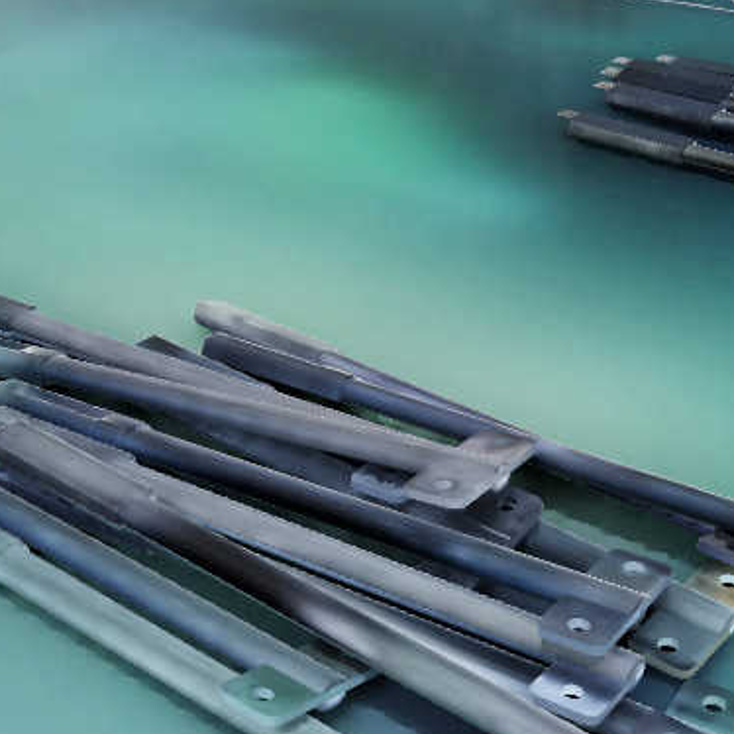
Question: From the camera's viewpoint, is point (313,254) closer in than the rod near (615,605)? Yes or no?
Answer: no

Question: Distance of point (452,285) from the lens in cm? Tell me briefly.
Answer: Point (452,285) sits about 20.8 centimeters away.

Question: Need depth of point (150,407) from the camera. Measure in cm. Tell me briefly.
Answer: Close to 16.8 centimeters.

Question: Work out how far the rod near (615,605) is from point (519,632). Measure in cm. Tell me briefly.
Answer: That's roughly 1.0 centimeters.

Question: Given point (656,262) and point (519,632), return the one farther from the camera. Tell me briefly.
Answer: The farther one is point (656,262).

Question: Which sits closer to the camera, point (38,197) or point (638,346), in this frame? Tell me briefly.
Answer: It's point (638,346).

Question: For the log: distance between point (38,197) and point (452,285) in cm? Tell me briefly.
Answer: roughly 8.2 centimeters

